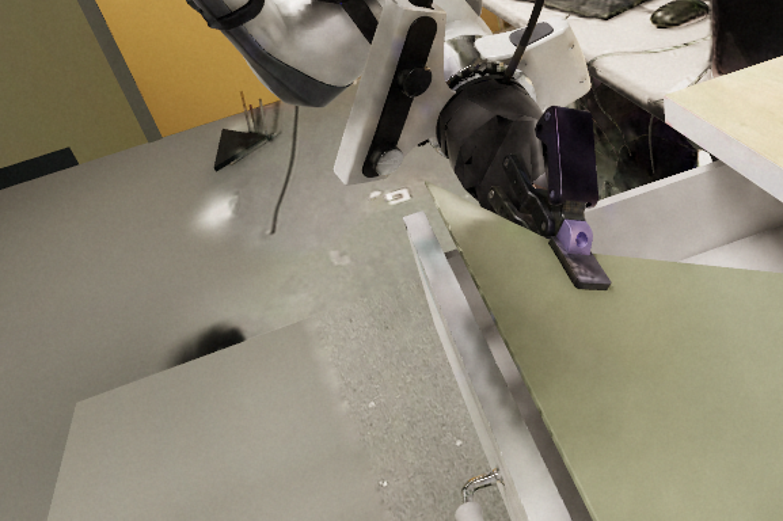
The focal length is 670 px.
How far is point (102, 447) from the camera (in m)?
1.638
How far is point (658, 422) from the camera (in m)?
0.295
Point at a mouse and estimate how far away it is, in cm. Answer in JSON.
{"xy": [660, 18], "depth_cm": 116.4}
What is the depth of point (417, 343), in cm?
169.8
